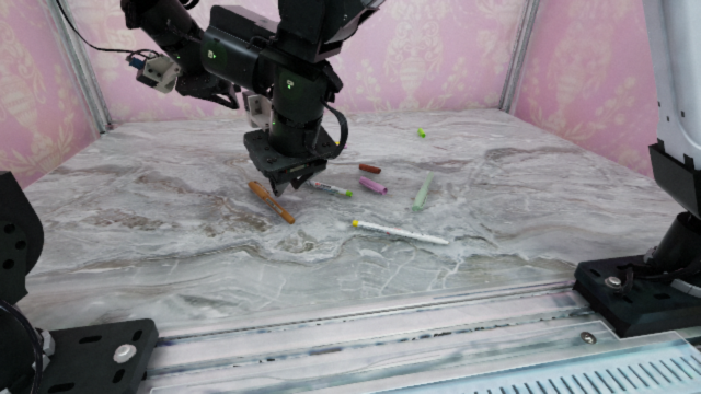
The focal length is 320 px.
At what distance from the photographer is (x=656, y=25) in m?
0.235

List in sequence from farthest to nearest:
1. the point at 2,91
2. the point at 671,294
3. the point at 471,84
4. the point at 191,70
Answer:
the point at 471,84 > the point at 2,91 > the point at 191,70 > the point at 671,294

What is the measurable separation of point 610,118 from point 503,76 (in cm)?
36.7

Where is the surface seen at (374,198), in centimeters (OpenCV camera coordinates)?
(3.8, 0.3, 51.3)

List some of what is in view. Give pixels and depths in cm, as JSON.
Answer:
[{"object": "brown pen", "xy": [278, 208], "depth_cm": 46.3}, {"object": "white pen", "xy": [312, 184], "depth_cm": 53.7}]

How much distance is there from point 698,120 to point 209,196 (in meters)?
0.566

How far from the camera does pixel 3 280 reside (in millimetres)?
202

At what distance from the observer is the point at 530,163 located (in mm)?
638

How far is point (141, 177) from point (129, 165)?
0.239 feet

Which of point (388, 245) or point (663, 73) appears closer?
point (663, 73)

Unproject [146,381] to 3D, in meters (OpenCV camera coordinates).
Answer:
(-0.166, 0.150, 0.258)

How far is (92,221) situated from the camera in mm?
450

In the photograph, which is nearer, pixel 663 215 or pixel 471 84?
pixel 663 215

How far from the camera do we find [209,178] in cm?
56.9

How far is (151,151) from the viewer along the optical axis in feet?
2.222

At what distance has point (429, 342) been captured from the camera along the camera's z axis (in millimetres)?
291

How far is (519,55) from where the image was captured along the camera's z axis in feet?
3.154

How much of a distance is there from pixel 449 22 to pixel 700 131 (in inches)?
31.07
